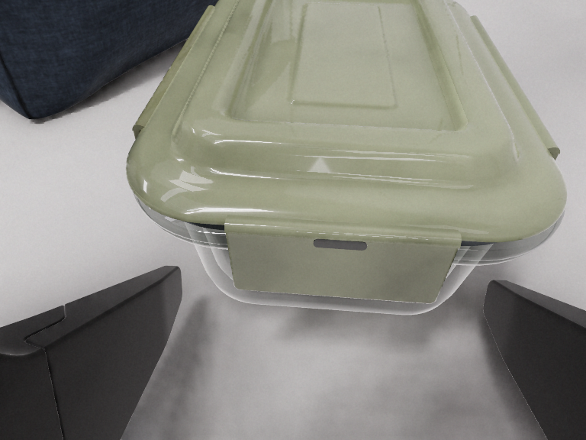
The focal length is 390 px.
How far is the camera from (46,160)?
0.570ft

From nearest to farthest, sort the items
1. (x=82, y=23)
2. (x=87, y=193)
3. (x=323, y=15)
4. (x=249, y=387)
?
1. (x=249, y=387)
2. (x=323, y=15)
3. (x=87, y=193)
4. (x=82, y=23)

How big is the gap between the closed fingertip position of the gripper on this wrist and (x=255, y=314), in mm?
28

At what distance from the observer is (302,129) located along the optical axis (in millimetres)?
83

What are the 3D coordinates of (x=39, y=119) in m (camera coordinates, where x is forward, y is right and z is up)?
(0.195, -0.126, 0.050)

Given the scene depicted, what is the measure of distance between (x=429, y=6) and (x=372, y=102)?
0.062m

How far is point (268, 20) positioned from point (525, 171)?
9.6cm

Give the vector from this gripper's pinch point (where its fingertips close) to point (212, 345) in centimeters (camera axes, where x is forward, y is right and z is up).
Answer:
(0.5, -3.5, -1.7)

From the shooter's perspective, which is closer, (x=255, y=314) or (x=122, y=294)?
(x=122, y=294)

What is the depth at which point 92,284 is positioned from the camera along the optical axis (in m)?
0.130

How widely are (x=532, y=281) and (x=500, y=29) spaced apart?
220 mm

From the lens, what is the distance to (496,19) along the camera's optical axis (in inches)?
11.33

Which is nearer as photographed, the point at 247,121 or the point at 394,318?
the point at 247,121

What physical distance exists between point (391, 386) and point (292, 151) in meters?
0.072

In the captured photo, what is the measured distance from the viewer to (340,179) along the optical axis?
8.1cm

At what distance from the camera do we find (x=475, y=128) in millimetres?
84

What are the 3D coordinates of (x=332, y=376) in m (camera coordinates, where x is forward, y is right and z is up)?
(0.110, 0.011, -0.044)

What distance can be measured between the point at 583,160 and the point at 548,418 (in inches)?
5.47

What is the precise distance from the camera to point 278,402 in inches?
4.15

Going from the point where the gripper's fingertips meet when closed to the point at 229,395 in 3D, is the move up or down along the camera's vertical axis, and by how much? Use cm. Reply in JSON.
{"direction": "down", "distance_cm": 2.8}

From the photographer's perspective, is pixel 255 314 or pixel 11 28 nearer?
pixel 255 314

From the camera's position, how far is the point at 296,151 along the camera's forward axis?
0.081 meters

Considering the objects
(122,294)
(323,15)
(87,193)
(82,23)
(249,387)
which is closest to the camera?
(122,294)

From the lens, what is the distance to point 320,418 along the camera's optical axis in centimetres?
10.3

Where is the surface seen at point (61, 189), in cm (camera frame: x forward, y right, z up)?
(16.1, -9.5, 1.3)

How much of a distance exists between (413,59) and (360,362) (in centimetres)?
9.0

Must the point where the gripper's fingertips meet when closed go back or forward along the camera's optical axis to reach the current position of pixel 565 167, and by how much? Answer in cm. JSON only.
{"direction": "forward", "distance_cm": 6.2}
